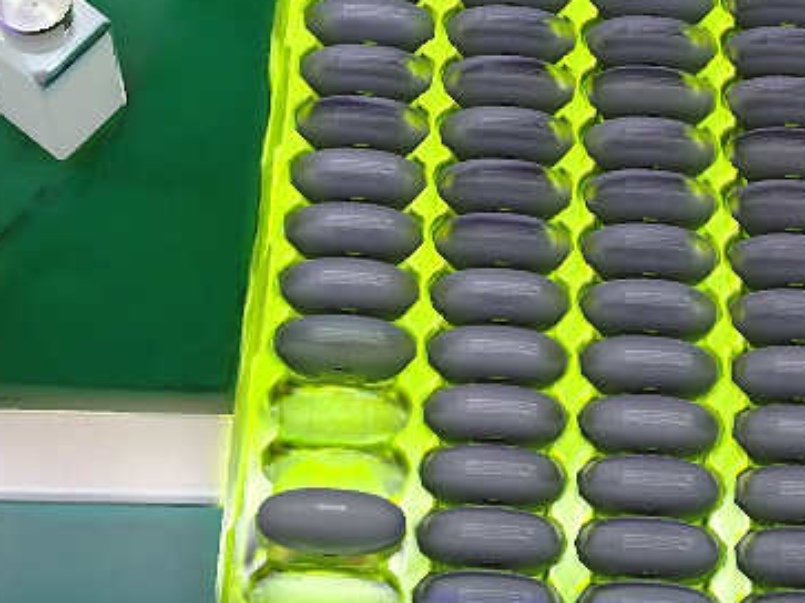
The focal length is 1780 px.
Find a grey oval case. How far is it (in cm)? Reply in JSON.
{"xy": [615, 546], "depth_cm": 83.2}
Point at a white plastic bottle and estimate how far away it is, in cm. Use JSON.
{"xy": [36, 63], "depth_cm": 86.2}
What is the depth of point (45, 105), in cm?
87.7
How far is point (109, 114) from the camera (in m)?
0.939
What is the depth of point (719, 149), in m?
0.935
